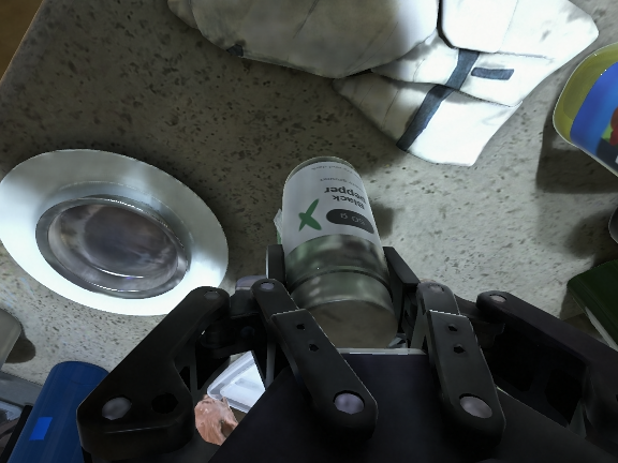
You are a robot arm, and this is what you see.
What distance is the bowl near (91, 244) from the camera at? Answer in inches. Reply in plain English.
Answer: The bowl near (91, 244) sits 14.3 inches from the camera.
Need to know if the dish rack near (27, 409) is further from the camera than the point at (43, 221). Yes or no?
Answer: Yes.
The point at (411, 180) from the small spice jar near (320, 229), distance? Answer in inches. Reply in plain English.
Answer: The segment joining the point at (411, 180) and the small spice jar near (320, 229) has a length of 8.7 inches.
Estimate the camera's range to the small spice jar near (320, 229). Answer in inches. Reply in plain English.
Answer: The range from the camera to the small spice jar near (320, 229) is 5.9 inches.
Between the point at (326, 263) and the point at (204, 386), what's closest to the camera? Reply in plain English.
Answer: In the depth comparison of the point at (326, 263) and the point at (204, 386), the closer one is the point at (204, 386).
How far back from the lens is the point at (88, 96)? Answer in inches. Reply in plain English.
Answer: The point at (88, 96) appears at a camera distance of 10.7 inches.
